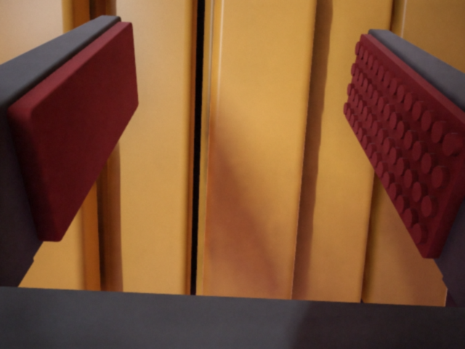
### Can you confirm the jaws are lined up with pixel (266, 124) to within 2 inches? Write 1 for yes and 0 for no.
1

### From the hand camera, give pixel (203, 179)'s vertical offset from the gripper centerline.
2 inches down

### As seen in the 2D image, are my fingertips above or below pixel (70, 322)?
above

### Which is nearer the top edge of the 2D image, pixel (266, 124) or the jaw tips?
the jaw tips

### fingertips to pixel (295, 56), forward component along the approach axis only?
1 inch

